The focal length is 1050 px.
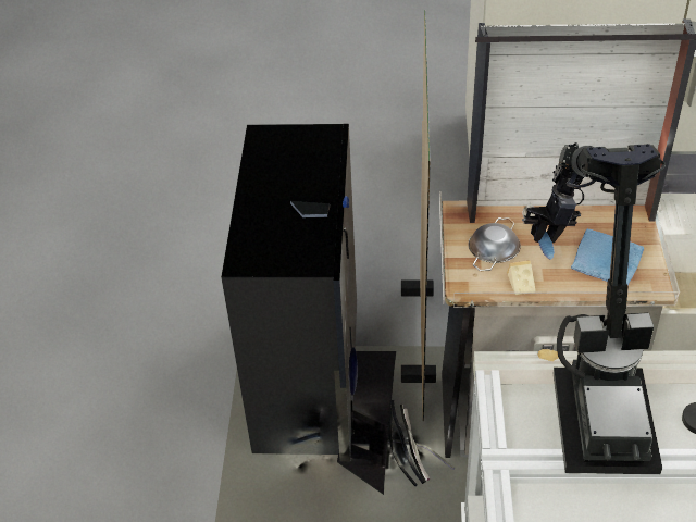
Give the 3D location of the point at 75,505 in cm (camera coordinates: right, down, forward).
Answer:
(-55.3, 49.5, 213.7)

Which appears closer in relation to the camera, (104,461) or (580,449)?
(580,449)

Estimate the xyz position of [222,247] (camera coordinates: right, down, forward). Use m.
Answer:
(-0.317, -0.034, 2.656)

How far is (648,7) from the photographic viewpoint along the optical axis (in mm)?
2276

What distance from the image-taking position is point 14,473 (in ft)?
7.207

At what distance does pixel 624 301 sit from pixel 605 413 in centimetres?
16.5

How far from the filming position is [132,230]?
2.714 metres

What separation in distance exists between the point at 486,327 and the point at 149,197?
1.241m

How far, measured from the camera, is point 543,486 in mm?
1595

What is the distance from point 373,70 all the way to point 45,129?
3.216ft

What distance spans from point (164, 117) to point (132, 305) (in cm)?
73.6

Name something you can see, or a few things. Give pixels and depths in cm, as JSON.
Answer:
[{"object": "flat trapezoidal slab", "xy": [301, 207], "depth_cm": 194.3}, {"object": "yellow cheese", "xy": [523, 280], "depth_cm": 180.8}, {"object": "silver metal pot", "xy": [487, 238], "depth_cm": 186.3}]

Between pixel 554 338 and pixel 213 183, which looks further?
pixel 213 183

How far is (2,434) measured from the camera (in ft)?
7.445

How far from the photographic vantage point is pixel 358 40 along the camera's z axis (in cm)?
329.4

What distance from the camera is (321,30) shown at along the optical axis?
3.341m

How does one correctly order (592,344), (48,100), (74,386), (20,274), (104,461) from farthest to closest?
(48,100) > (20,274) > (74,386) > (104,461) > (592,344)

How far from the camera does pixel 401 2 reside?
3443mm
